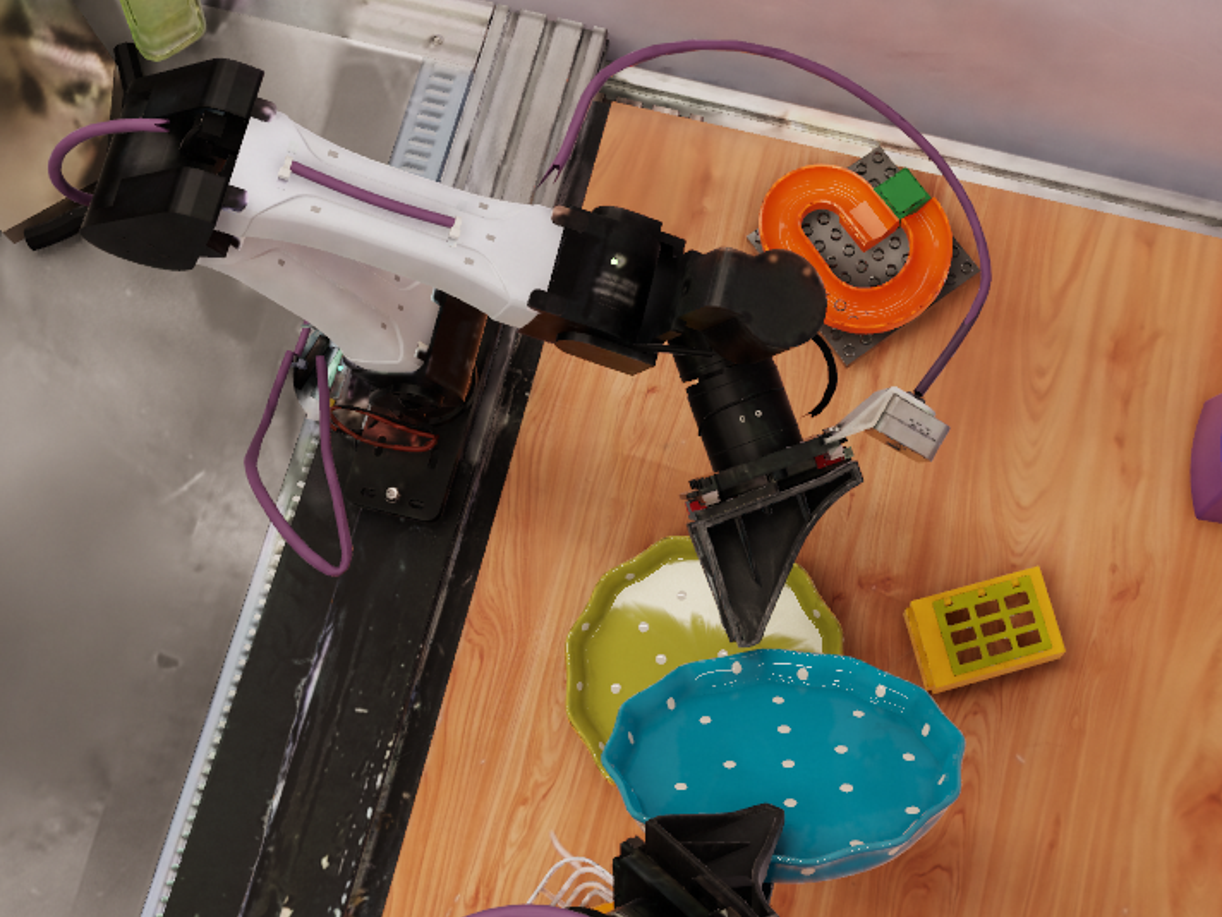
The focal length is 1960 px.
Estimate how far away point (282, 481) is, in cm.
142.8
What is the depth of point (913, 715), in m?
1.134
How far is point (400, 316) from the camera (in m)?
1.259
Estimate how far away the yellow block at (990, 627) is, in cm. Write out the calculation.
Actual span ≈ 10.4 cm
Endpoints: (913, 650), (1053, 610)
Span in the image = sqrt((1053 - 913)^2 + (650 - 610)^2) = 146 px
Distance from the camera = focal length * actual span / span in the image = 1960 * 10.4 / 146 = 139.6 cm
